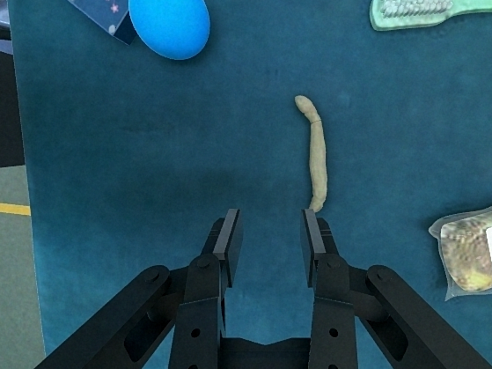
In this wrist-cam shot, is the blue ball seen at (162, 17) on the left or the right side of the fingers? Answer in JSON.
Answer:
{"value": "left"}
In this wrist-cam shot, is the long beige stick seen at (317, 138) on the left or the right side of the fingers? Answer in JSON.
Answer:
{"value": "right"}
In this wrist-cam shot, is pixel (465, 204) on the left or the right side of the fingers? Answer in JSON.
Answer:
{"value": "right"}
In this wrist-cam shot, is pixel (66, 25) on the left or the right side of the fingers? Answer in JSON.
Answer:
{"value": "left"}
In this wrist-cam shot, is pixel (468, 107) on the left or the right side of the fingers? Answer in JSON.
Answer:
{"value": "right"}
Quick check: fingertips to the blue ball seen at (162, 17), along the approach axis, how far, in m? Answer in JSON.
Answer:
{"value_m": 0.102}
